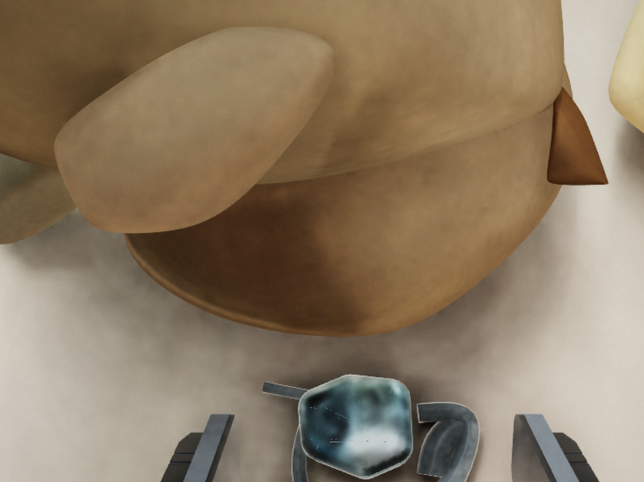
estimated depth of the point at [196, 39] - 12.5 centimeters
distance from the dark gadget at [365, 436] to the point at [429, 24] - 12.3 centimeters
the dark gadget at [365, 436] depth from viewpoint - 21.1 centimeters
distance the point at [542, 284] to the point at [288, 106] - 15.0 centimeters
the point at [575, 152] range from camera - 17.6 centimeters
viewer distance to the point at [288, 106] - 12.3 centimeters
measured depth of the point at [429, 24] - 13.9 centimeters
range to the point at [567, 80] - 20.7 centimeters
